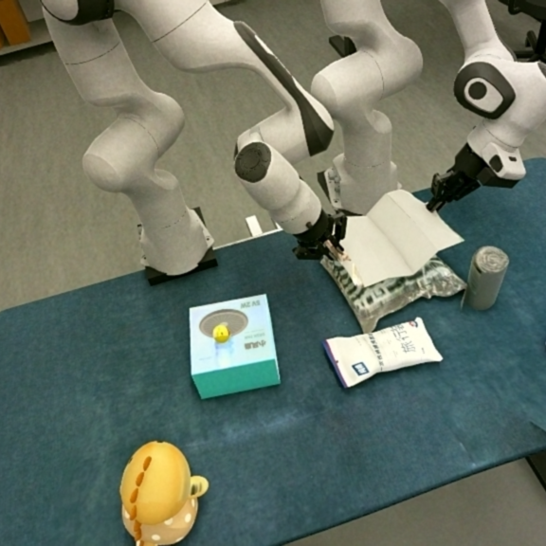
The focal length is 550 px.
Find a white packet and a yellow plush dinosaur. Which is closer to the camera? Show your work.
White packet: pixel (373, 348), depth ≈ 107.4 cm
Yellow plush dinosaur: pixel (153, 507), depth ≈ 81.3 cm
Comparison: 81.3 < 107.4
Closer to the camera: yellow plush dinosaur
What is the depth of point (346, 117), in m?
1.137
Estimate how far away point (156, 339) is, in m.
1.218
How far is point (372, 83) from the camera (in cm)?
110.2
